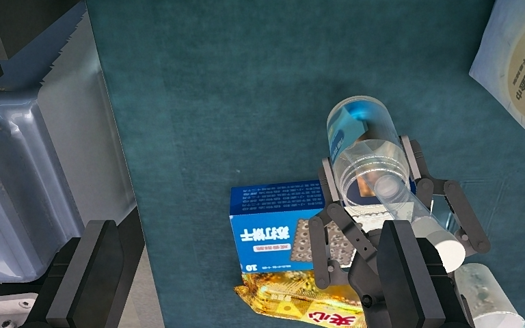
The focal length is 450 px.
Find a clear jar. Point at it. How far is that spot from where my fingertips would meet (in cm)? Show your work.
Where the fingertips would meet: pixel (250, 225), depth: about 15.1 cm
Clear jar: pixel (359, 141), depth: about 34.8 cm
Ahead = object depth - fingertip depth = 34.8 - 15.1 = 19.7 cm
Right of the fingertips: about 8.0 cm
Down from the fingertips: about -3.8 cm
Distance = sqrt(ahead^2 + right^2 + down^2) = sqrt(19.7^2 + 8.0^2 + (-3.8)^2) = 21.6 cm
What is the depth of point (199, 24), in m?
0.41
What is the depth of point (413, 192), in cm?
47.0
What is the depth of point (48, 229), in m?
0.61
